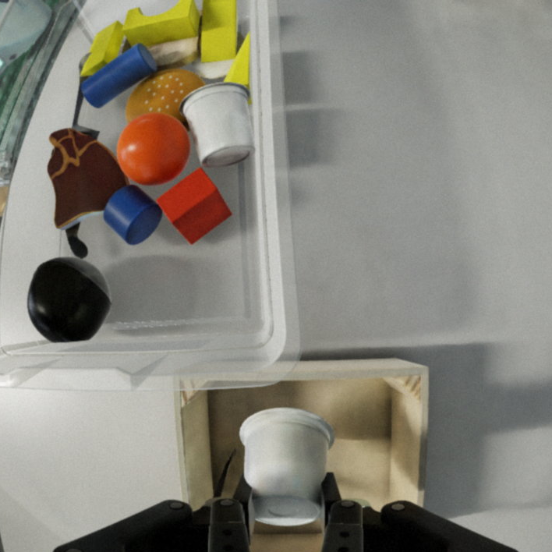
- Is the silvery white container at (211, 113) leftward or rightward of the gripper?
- left
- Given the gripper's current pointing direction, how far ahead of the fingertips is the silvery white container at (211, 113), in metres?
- ~0.020 m
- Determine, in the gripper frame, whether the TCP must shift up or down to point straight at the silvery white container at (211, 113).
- up
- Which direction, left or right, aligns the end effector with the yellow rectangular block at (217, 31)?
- left
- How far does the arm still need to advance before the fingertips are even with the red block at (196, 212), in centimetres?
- ~3.8 cm
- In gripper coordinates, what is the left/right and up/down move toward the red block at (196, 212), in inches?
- left by 2.3 in, up by 6.0 in
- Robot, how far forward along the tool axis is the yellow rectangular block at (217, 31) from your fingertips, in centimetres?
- ~4.7 cm
